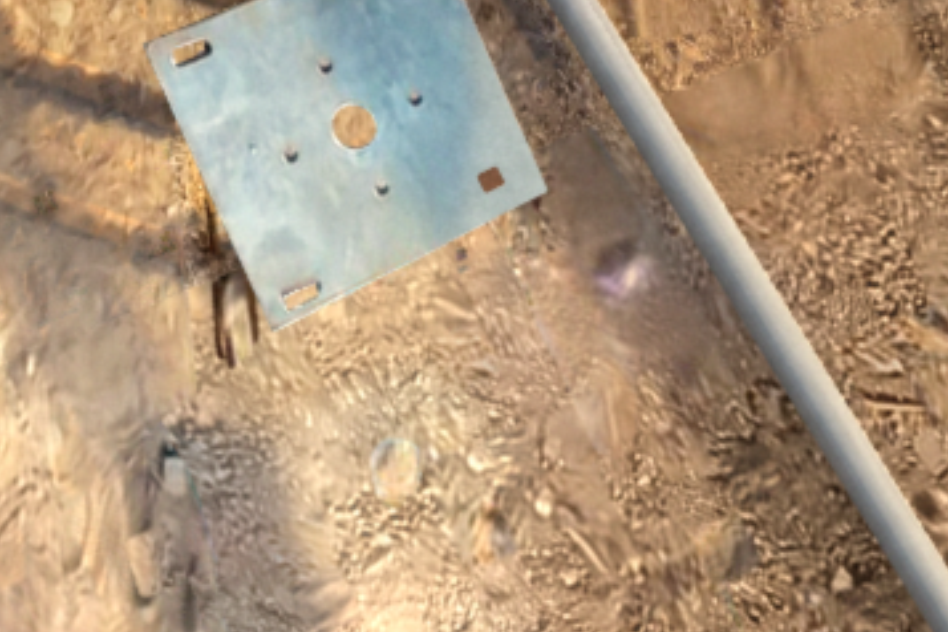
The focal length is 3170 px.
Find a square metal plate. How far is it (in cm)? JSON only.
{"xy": [458, 110], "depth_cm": 300.5}
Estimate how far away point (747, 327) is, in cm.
310.9
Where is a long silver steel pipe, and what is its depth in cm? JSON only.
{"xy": [800, 381], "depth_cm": 308.5}
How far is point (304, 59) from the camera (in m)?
2.995
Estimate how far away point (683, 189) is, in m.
3.120
